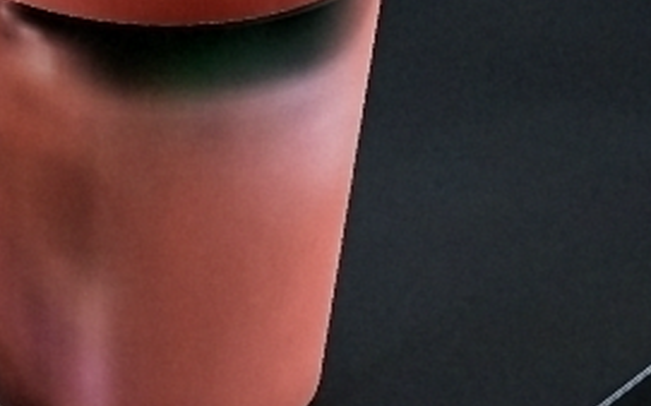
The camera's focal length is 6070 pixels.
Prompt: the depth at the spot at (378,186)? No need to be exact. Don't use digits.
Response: One hundred twenty-five centimetres

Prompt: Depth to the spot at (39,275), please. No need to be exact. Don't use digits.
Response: One hundred thirteen centimetres

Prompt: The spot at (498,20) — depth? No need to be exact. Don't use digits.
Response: One hundred thirty-two centimetres

